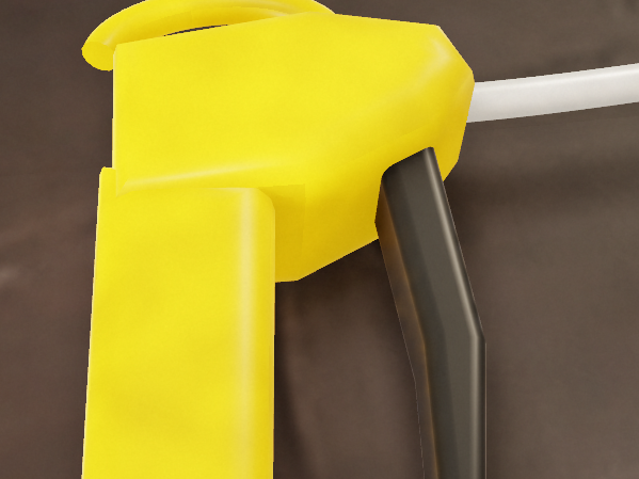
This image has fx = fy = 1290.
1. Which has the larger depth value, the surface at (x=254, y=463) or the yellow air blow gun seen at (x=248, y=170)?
the yellow air blow gun seen at (x=248, y=170)
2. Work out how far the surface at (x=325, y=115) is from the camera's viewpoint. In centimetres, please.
about 20.4 centimetres
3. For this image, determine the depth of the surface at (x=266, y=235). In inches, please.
about 7.7 inches
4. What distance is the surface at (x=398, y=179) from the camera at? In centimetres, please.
about 20.8 centimetres
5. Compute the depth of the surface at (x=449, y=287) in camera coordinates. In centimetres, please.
about 19.5 centimetres
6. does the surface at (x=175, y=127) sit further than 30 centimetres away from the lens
no
